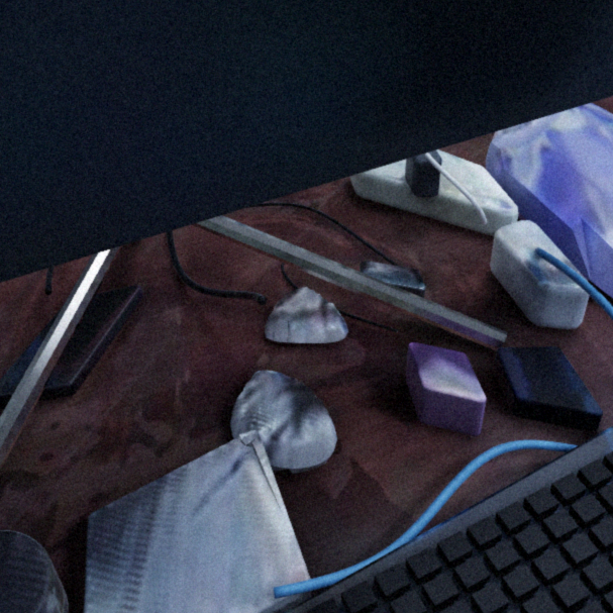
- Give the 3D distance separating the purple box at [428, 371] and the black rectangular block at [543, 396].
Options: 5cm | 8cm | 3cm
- 8cm
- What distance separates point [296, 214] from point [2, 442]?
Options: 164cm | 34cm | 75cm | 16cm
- 34cm
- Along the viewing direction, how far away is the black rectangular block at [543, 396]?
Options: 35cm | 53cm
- 53cm
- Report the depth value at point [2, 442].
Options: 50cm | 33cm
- 50cm
